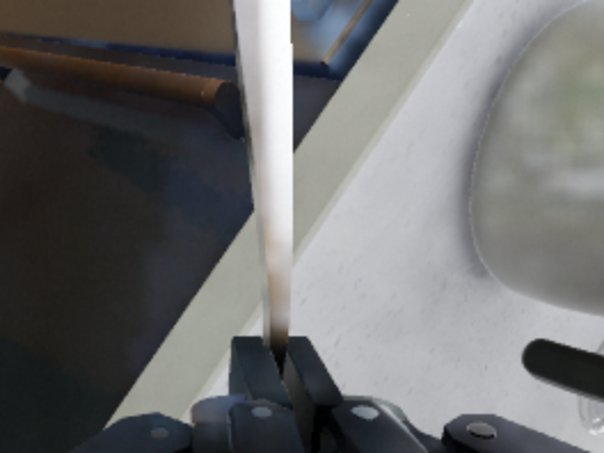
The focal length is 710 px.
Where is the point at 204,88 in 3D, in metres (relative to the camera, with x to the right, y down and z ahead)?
(-0.051, -0.068, 0.361)

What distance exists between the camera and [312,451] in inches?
5.24

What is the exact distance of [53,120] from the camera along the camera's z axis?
0.50 m

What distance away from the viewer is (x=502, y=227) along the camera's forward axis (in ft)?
1.17

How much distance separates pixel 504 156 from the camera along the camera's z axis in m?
0.35

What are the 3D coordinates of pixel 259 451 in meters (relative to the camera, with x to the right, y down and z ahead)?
(-0.007, 0.035, 0.108)

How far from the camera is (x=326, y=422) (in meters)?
0.13

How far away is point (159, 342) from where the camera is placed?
1.073 ft

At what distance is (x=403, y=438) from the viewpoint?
0.12 metres

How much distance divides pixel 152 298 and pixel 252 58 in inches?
8.85

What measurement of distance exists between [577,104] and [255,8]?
22.6cm

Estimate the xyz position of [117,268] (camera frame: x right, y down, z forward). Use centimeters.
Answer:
(-10.0, 2.3, 37.3)

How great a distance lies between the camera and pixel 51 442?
32.5 centimetres

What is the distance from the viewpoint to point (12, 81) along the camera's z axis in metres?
0.58
